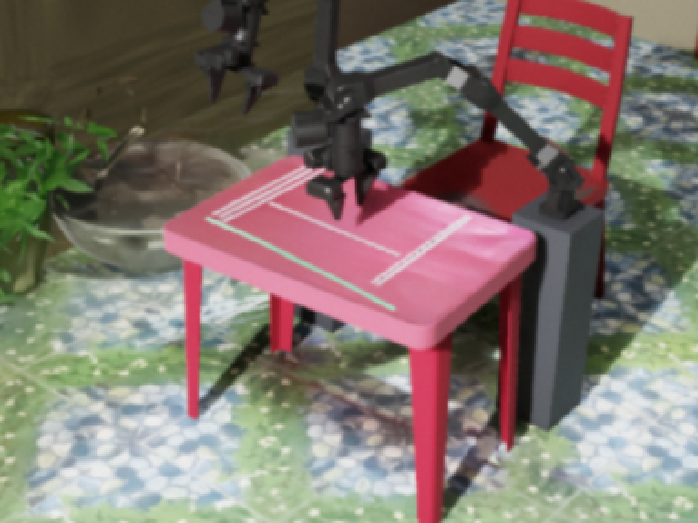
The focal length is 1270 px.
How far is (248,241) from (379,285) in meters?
0.301

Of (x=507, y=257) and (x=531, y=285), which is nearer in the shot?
(x=507, y=257)

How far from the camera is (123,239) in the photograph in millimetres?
3234

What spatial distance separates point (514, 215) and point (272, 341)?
0.728 metres

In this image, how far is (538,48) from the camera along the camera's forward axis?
3.138 m

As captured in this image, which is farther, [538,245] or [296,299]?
[538,245]

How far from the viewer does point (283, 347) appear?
3.051 m

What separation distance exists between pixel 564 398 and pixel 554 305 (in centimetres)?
26.8

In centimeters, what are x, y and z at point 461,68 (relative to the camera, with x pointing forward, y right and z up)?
(242.2, 21.6, 36.9)

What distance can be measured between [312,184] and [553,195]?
0.514 metres

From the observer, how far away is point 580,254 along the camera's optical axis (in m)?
2.596

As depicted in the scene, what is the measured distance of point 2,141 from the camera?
9.768 feet

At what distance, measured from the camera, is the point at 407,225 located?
2.552m

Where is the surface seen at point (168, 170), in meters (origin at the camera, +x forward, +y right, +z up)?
(3.564, -0.503, 0.254)

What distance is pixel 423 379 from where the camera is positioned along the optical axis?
2.343 metres

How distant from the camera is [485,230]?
2536 mm

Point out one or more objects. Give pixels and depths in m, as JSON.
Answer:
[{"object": "red chair", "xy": [589, 19], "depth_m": 3.036}]

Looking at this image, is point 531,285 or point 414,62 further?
point 531,285
